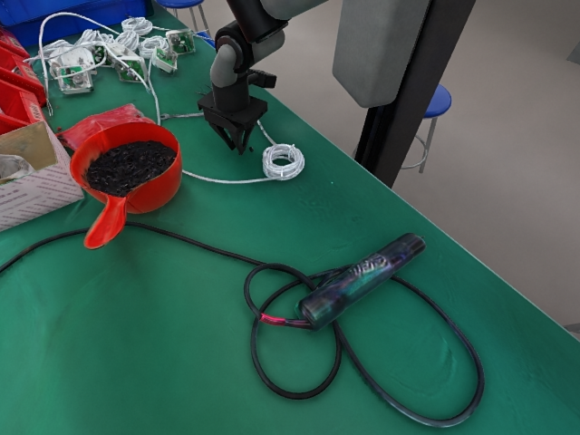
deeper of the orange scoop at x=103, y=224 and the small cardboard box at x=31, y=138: small cardboard box
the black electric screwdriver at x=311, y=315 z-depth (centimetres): 37
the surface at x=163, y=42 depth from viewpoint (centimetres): 81
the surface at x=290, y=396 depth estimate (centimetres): 34
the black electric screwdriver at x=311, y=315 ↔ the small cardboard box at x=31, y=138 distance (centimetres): 55
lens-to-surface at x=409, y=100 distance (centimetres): 75
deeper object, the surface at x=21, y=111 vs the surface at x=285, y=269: surface at x=21, y=111
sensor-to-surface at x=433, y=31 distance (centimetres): 62
